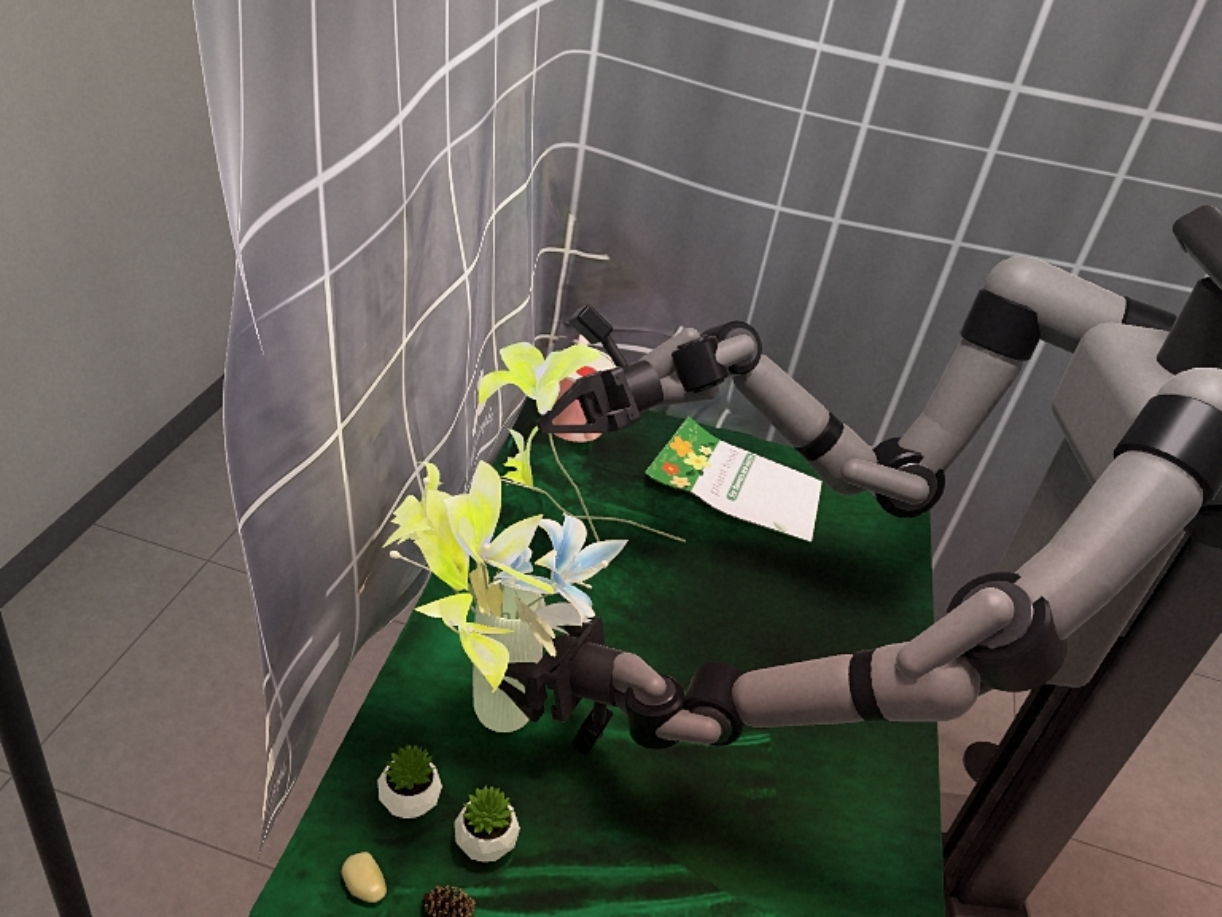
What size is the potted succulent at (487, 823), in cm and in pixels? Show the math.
Real span: about 6.2 cm
Endpoints: (458, 844), (511, 807)
Apparent span = sqrt((511 - 458)^2 + (844 - 807)^2) = 65 px
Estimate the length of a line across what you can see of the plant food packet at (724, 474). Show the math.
Real span: about 25.2 cm
Endpoints: (665, 446), (815, 518)
Apparent span = sqrt((815 - 665)^2 + (518 - 446)^2) = 166 px
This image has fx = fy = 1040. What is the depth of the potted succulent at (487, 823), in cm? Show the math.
Distance = focal length * real span / apparent span = 1040 * 6.2 / 65 = 99.2 cm
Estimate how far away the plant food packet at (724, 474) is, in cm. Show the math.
Distance = focal length * real span / apparent span = 1040 * 25.2 / 166 = 157.9 cm
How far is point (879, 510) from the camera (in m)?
1.60
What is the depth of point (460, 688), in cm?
121.4
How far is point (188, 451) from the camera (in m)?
2.60
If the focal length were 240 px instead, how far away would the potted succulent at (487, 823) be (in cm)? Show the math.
Distance = focal length * real span / apparent span = 240 * 6.2 / 65 = 22.9 cm
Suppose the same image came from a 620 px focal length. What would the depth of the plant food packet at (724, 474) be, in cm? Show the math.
Distance = focal length * real span / apparent span = 620 * 25.2 / 166 = 94.1 cm
